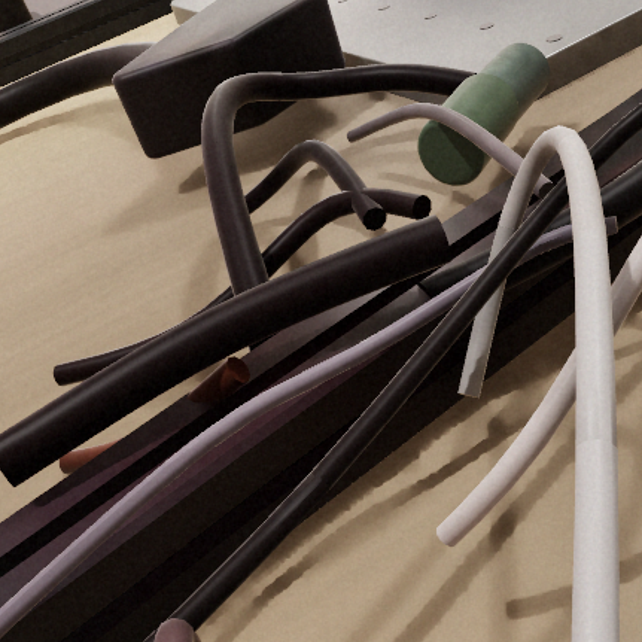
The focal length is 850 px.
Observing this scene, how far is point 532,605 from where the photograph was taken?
13.8 centimetres

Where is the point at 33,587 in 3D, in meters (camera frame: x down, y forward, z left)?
(0.041, 0.129, 0.044)

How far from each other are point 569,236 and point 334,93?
15.3 centimetres

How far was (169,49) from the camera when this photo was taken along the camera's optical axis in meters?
0.314

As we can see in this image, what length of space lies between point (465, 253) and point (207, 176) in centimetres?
7.7

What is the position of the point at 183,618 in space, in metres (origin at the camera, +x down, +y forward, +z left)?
(0.040, 0.113, 0.018)

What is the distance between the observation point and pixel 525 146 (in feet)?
0.905

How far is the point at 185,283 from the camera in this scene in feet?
0.885

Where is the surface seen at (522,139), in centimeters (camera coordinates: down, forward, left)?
(-5.9, 28.1, -6.5)

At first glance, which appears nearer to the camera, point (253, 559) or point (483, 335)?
point (253, 559)

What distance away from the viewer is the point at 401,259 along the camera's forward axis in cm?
16.4

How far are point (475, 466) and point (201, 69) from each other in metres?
0.194

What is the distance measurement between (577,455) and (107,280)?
0.224m

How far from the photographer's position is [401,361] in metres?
0.169

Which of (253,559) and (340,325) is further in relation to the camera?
(340,325)

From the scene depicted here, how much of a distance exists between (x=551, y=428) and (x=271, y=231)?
0.571 feet

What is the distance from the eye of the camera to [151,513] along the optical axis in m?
0.147

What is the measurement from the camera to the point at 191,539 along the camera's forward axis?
0.153 meters

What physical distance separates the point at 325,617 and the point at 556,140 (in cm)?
9.2

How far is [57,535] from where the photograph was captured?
154 mm
